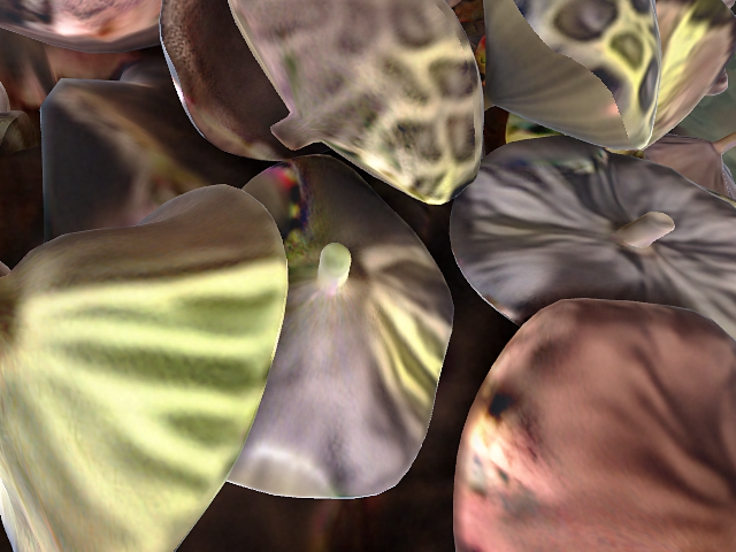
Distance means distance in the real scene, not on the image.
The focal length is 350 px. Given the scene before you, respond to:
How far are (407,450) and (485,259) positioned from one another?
6.8 centimetres

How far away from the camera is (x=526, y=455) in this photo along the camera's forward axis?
0.096m

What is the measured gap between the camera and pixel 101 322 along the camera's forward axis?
7.0 centimetres

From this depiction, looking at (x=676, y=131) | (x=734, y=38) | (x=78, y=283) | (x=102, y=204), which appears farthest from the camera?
(x=676, y=131)

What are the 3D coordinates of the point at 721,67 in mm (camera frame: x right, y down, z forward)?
(225, -133, 223)

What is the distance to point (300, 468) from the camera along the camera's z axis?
0.301 ft

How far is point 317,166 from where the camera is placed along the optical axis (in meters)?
0.141

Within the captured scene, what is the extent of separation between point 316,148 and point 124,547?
14.9 cm

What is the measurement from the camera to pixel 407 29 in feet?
0.389

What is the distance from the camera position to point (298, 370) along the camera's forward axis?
0.310 feet

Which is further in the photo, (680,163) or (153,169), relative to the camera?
(680,163)

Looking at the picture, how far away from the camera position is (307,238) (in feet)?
0.370

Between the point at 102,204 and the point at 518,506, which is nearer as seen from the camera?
the point at 518,506

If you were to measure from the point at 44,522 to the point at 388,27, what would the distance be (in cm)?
15.9

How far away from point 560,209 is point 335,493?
13.2cm

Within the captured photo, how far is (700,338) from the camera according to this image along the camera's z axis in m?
0.104

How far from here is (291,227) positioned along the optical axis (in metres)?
0.117

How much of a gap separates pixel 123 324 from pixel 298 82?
91 millimetres

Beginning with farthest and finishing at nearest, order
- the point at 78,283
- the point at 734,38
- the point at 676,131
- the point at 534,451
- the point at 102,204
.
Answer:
the point at 676,131
the point at 734,38
the point at 102,204
the point at 534,451
the point at 78,283

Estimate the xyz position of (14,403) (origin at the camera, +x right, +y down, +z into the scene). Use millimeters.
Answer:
(-67, 24, 67)

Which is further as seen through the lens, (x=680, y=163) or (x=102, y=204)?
(x=680, y=163)

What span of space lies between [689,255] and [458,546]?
0.444 feet

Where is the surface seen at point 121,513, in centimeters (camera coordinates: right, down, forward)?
(-5.2, 5.0, 7.4)
